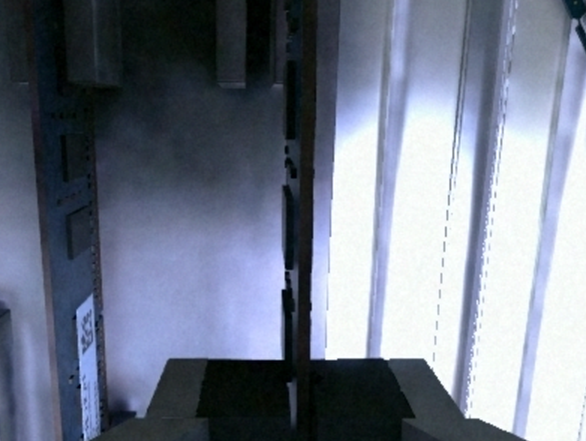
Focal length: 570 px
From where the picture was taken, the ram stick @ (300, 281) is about 0.058 metres away.
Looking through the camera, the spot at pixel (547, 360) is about 0.147 metres away.
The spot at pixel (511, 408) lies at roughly 0.149 metres from the camera.
